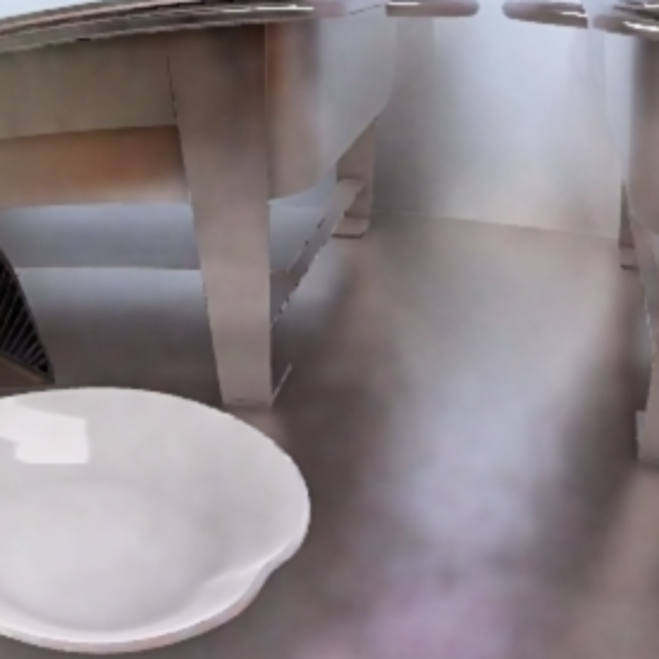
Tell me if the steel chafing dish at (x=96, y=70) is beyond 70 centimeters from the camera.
No.
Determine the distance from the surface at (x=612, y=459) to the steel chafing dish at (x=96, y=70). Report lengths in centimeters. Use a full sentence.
As the crow flies, the surface at (x=612, y=459) to the steel chafing dish at (x=96, y=70) is 29.6 centimeters.
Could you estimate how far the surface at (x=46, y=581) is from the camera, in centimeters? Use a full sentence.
Looking through the camera, the surface at (x=46, y=581) is about 27.3 centimeters away.
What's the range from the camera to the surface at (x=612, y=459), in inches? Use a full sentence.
From where the picture was taken, the surface at (x=612, y=459) is about 13.5 inches away.
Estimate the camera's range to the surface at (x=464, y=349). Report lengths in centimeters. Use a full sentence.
From the lens, the surface at (x=464, y=349) is about 43.9 centimeters away.
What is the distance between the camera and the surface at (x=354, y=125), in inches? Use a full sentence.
In camera coordinates, the surface at (x=354, y=125) has a depth of 16.7 inches.
